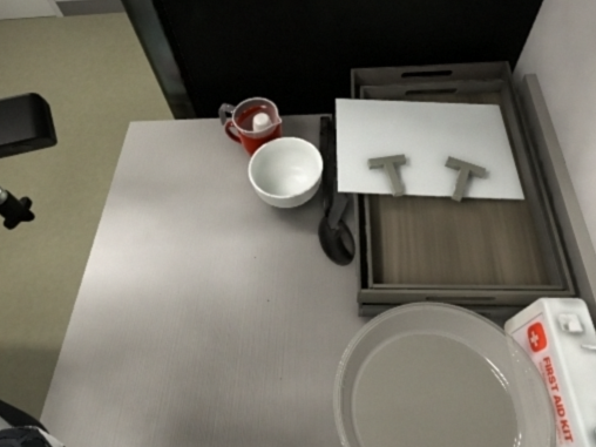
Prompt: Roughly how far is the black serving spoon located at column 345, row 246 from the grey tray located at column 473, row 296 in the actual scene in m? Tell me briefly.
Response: Roughly 0.214 meters.

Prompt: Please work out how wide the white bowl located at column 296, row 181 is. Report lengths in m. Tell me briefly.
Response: Somewhere near 0.130 meters.

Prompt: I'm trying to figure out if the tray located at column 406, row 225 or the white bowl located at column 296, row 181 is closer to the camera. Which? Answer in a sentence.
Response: The tray is closer.

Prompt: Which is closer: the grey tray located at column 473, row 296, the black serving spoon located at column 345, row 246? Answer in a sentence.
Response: The grey tray is closer.

